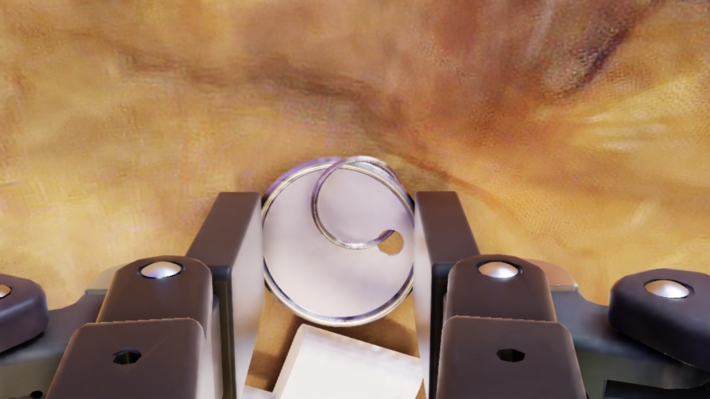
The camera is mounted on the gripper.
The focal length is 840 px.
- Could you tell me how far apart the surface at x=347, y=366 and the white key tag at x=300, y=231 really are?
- 35mm.
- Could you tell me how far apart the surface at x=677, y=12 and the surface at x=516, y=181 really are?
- 45mm.
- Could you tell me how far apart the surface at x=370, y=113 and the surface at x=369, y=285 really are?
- 31mm.
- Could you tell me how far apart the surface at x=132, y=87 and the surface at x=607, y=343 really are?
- 95mm.
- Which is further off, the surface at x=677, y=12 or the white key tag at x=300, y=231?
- The white key tag at x=300, y=231.
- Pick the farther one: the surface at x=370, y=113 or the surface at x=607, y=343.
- The surface at x=370, y=113.
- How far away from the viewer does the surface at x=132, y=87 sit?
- 149mm.
